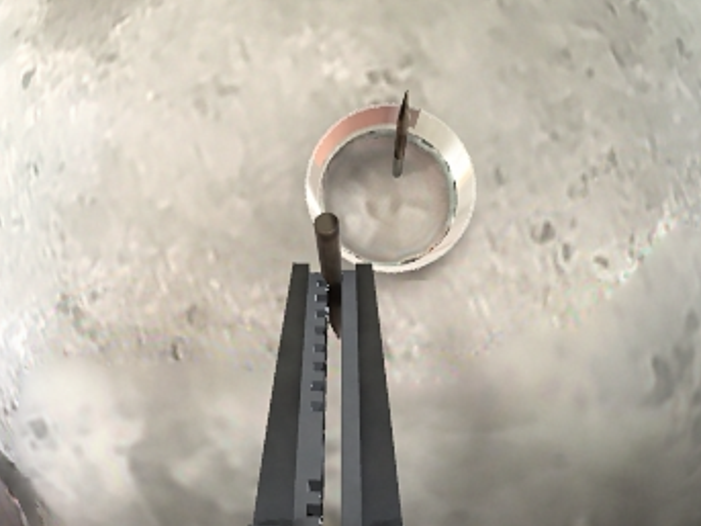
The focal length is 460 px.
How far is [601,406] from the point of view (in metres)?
0.205

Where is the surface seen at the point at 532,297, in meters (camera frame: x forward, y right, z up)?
(0.207, 0.086, -0.018)

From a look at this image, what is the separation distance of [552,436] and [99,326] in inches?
9.45

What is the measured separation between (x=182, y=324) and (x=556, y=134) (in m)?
0.207

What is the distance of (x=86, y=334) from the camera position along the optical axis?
21.7cm

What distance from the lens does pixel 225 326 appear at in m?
0.213

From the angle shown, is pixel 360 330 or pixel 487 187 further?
pixel 487 187

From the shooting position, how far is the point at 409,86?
20.9cm

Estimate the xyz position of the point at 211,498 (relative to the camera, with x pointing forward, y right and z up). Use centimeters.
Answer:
(21.5, -7.2, -12.6)

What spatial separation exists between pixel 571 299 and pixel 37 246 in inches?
11.25

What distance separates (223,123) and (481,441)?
20.1cm

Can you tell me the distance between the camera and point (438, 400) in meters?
0.209

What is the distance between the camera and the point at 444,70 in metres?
0.208

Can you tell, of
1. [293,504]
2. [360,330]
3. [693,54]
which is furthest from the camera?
[693,54]

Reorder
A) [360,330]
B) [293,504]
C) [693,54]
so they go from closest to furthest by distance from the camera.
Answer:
[293,504], [360,330], [693,54]

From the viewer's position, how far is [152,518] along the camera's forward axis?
0.710 ft

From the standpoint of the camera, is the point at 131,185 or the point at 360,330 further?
the point at 131,185

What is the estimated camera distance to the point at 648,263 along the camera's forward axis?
0.667ft

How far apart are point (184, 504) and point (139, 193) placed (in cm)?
16.8

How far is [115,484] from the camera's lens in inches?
8.56

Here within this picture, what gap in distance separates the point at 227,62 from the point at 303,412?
0.196 metres

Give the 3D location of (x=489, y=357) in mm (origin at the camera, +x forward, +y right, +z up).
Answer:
(208, 65, -45)
